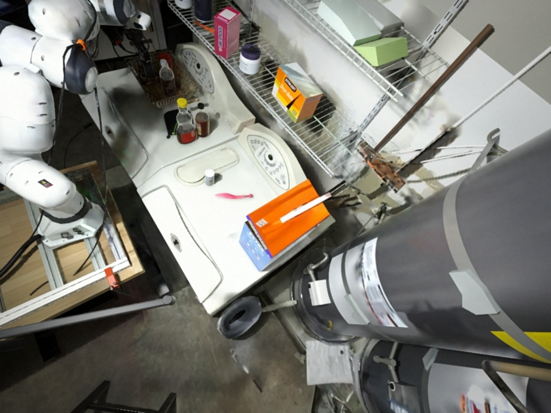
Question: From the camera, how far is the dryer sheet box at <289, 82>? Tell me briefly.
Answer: I'd estimate 906 mm.

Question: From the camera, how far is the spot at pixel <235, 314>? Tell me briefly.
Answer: I'd estimate 1740 mm.

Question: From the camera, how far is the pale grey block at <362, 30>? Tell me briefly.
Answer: I'd estimate 644 mm.

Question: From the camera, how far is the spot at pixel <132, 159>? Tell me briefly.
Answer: I'd estimate 1144 mm.

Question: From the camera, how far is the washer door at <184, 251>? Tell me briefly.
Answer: I'd estimate 1021 mm.

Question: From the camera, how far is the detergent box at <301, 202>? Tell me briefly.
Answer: I'd estimate 861 mm.

